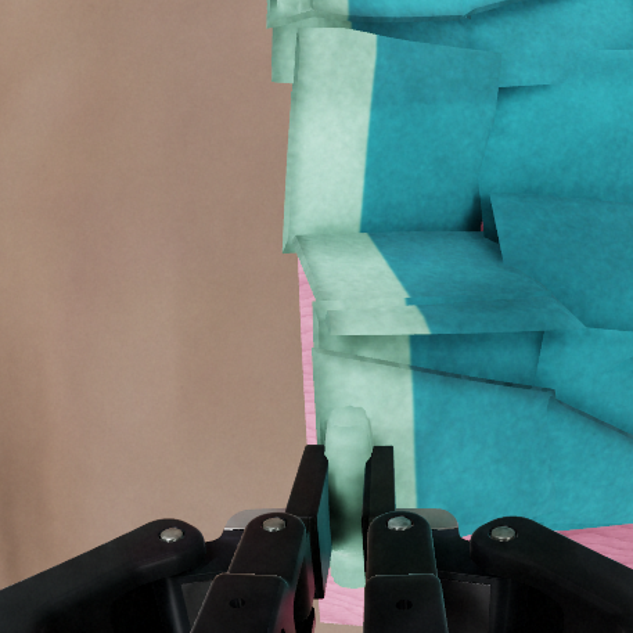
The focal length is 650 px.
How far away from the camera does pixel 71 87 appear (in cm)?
46.9

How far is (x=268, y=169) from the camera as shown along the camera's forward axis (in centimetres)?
40.7

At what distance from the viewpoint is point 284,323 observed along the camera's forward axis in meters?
0.401

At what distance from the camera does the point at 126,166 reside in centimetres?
44.7

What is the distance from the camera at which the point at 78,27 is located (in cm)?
47.0

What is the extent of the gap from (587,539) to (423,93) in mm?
190

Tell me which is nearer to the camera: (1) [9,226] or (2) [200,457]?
(2) [200,457]

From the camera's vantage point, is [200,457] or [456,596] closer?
[456,596]

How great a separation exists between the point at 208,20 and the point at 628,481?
396 millimetres

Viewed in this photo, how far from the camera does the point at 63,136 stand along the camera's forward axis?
0.470 m

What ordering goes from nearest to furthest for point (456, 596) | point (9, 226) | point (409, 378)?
point (456, 596) < point (409, 378) < point (9, 226)

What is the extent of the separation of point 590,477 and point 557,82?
0.147 metres

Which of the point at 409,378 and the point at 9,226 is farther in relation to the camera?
the point at 9,226

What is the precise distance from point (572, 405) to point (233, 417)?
0.841 feet

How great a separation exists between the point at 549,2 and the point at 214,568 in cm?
23.3

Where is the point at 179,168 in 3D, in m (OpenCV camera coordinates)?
(-0.095, -0.100, 0.431)

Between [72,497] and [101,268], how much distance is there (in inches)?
6.83

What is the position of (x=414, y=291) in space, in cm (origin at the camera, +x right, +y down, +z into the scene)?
(2.9, -0.7, 19.1)

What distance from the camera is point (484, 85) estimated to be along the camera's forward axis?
0.219 metres

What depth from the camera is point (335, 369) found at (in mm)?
167

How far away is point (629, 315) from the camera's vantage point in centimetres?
20.7

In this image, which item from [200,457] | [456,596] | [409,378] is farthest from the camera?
[200,457]

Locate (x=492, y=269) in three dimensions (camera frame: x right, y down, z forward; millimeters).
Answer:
(59, -15, 212)
